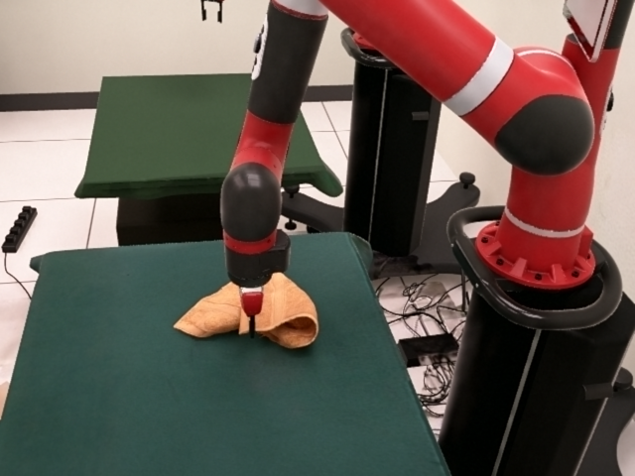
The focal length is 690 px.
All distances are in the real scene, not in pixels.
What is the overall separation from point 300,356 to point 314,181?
0.74 metres

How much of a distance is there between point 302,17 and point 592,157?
51.3 cm

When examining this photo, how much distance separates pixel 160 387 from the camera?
1188 mm

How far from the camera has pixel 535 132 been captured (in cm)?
87.2

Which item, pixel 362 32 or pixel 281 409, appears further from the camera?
pixel 281 409

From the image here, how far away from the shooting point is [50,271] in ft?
4.75

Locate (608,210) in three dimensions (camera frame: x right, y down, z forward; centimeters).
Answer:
(92.8, -8.7, 219.3)

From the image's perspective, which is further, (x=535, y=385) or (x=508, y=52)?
(x=535, y=385)

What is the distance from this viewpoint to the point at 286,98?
1087 millimetres

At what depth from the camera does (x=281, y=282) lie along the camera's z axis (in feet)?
4.55

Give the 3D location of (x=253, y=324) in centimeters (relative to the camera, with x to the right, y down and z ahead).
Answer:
(-11.0, 14.9, 118.3)

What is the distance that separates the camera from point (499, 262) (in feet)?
3.92

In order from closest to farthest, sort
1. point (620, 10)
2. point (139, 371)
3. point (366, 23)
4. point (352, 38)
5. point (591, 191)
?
point (366, 23)
point (620, 10)
point (591, 191)
point (139, 371)
point (352, 38)

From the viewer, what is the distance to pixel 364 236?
8.416 ft

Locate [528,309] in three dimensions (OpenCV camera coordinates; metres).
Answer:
(0.341, 0.116, 1.114)

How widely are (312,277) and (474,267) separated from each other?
1.287 ft

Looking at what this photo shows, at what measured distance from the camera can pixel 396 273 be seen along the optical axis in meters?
2.54

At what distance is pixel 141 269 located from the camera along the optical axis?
1.47 meters

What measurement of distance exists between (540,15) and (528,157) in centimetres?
185.6

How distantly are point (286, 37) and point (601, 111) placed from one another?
49.8cm

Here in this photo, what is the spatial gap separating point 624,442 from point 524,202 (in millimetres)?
1271

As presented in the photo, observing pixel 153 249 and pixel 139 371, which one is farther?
pixel 153 249

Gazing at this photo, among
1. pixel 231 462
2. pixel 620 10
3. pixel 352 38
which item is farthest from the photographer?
pixel 352 38
